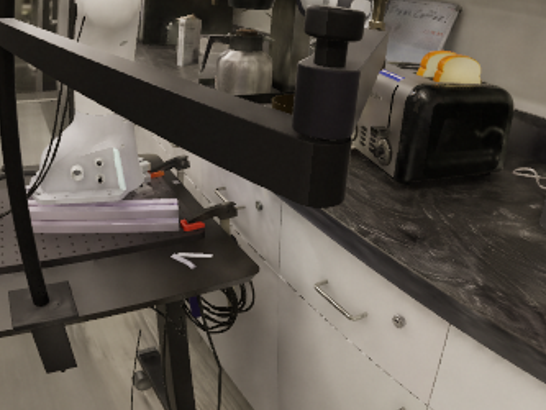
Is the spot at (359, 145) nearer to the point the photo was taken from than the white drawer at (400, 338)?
No.

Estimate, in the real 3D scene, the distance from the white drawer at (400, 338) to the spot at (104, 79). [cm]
~53 cm.

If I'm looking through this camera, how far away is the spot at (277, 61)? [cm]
~135 cm.

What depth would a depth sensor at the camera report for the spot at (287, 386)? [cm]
~103 cm.

